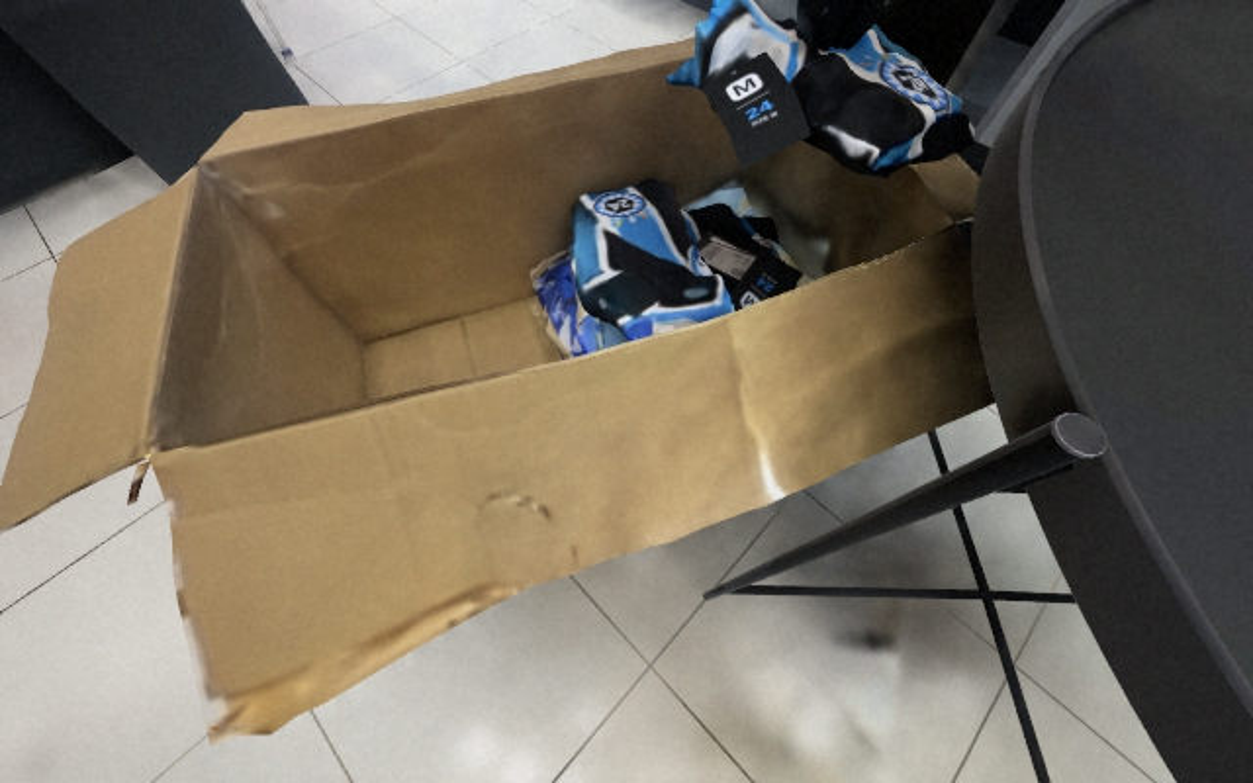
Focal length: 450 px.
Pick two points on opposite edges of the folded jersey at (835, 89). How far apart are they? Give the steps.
True size ≈ 23.9 cm
Edge pixels: (666, 78), (959, 98)
Size in pixels = sqrt((959 - 666)^2 + (98 - 78)^2) = 294 px
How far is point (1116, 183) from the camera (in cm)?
22.6
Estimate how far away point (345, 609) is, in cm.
29.1
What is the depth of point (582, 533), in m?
0.327
